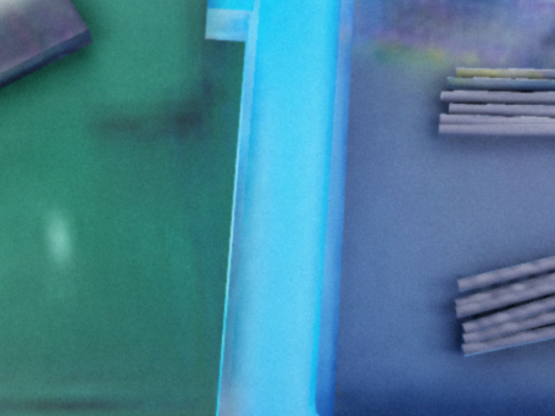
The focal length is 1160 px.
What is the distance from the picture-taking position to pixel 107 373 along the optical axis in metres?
0.280

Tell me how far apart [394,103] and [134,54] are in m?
0.067

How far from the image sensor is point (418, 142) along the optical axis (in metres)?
0.284

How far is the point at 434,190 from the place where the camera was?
11.07 inches

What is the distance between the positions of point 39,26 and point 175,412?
101 mm

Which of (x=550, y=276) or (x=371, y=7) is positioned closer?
(x=550, y=276)

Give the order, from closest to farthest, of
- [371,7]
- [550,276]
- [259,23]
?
[259,23]
[550,276]
[371,7]

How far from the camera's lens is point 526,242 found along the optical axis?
10.91 inches

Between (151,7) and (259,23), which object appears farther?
(151,7)

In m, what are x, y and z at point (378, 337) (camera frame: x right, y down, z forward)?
(0.024, 0.031, 0.276)

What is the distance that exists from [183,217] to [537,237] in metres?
0.085

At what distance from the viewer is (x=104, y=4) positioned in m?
0.298

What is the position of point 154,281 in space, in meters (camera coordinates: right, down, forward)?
(-0.031, 0.018, 0.285)

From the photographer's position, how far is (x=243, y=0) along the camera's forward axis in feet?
0.618

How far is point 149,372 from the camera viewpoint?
281 millimetres

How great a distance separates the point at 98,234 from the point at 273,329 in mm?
119

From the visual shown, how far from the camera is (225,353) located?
0.176m
